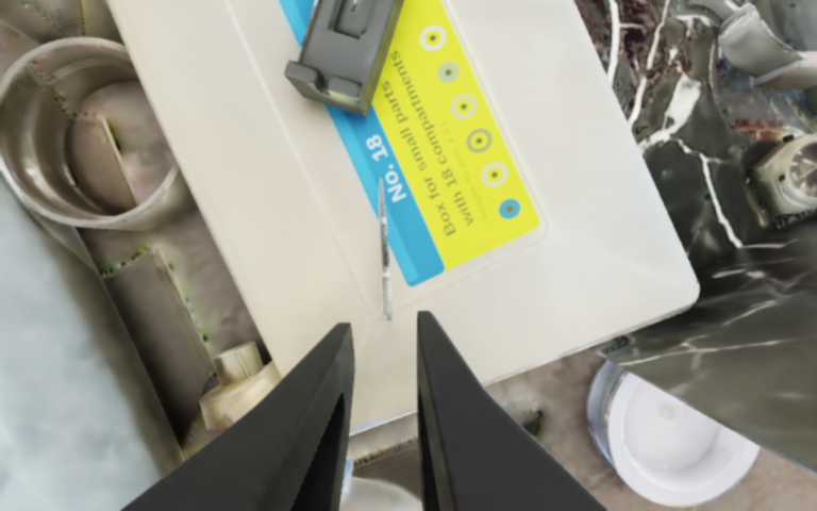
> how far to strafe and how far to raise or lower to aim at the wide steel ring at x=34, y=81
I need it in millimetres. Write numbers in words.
One hundred forty-five millimetres left, forty-four millimetres up.
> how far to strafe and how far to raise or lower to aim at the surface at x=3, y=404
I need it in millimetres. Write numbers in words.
One hundred fourteen millimetres left, thirty-three millimetres down.
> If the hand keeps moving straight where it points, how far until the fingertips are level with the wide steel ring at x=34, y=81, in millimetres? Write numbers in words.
Ninety-nine millimetres.
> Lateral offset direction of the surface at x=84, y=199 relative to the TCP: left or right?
Left.
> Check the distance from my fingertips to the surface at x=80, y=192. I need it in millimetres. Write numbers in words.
One hundred seventy-five millimetres.
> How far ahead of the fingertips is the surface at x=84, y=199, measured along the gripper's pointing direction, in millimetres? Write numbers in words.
Ninety-three millimetres.
